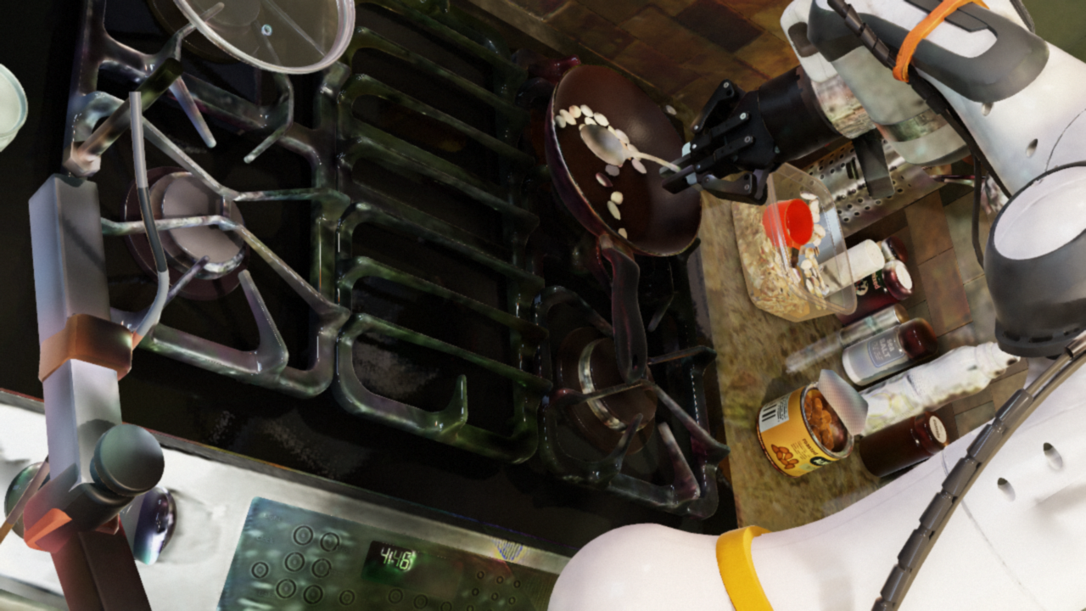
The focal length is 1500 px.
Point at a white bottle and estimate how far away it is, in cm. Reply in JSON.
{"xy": [884, 409], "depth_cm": 165.7}
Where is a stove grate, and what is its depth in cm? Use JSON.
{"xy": [689, 503], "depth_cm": 135.0}
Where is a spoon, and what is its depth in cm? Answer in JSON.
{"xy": [609, 145], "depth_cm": 136.7}
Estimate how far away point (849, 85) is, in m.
1.181
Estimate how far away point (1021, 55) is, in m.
0.982
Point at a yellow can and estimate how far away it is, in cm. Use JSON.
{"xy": [782, 429], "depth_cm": 152.4}
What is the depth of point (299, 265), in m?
1.184
